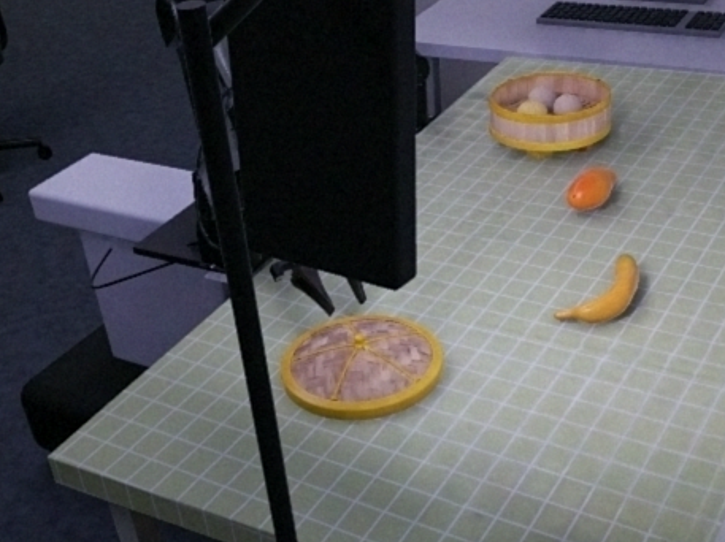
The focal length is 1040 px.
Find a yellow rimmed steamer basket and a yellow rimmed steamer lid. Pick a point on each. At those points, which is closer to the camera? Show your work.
Yellow rimmed steamer basket: pixel (598, 121), depth ≈ 183.6 cm
Yellow rimmed steamer lid: pixel (327, 357), depth ≈ 138.6 cm
Depths: 138.6 < 183.6
Closer: yellow rimmed steamer lid
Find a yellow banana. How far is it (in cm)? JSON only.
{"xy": [629, 276], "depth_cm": 146.2}
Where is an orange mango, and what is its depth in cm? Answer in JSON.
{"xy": [584, 197], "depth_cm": 166.9}
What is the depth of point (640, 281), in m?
1.52
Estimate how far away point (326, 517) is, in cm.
118.3
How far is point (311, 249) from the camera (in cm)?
97.9
